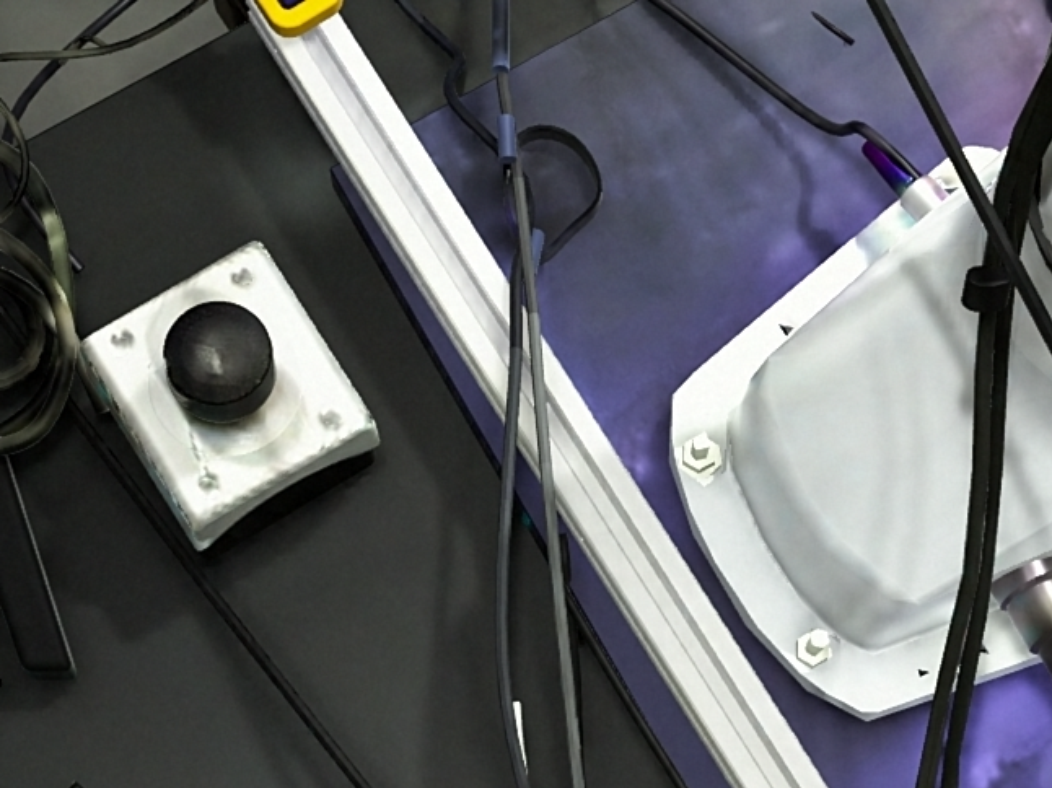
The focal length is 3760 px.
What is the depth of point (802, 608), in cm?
131.4
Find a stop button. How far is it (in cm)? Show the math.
Location: (285, 427)
Opposite edges: (164, 291), (299, 507)
Apparent size = √((299 - 164)² + (507 - 291)²) = 255 px
Real size ≈ 9.2 cm
Depth = focal length × real size / apparent size = 3760 × 9.2 / 255 = 135.7 cm
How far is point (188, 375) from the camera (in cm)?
127.1
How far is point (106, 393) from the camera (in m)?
1.31
